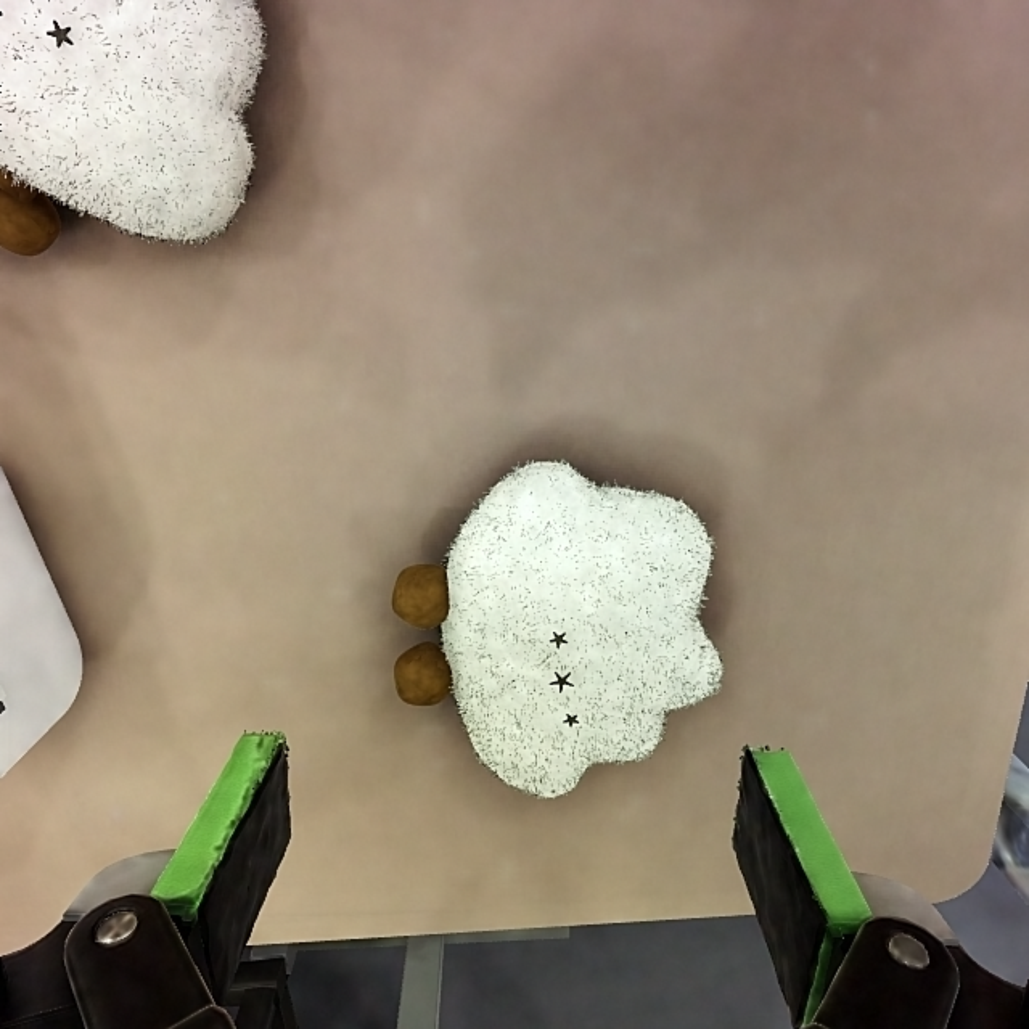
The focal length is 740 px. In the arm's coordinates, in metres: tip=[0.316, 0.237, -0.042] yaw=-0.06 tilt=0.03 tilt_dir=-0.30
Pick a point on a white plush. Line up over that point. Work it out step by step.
White plush: pixel (541, 705)
Spot straight below the gripper: (509, 621)
Gap right in the picture ≈ 0.010 m
Gap up in the picture ≈ -0.025 m
Picture right, in the arm's axes = (cos(yaw), sin(yaw)) = (cos(-0.06), sin(-0.06)) = (0.998, -0.060)
Picture up, in the arm's axes = (-sin(yaw), cos(yaw)) = (0.060, 0.998)
Move = gap right * picture right + gap up * picture up = 0.010 * (0.998, -0.060) + (-0.025) * (0.060, 0.998) = (0.008, -0.026) m
Goal = tip + move = (0.316, 0.237) + (0.008, -0.026) = (0.324, 0.211) m
Length of the move = sqrt(0.008^2 + (-0.026)^2) = 0.027 m
Lined up already (within 0.02 m)? 0.027 >= 0.02, so no
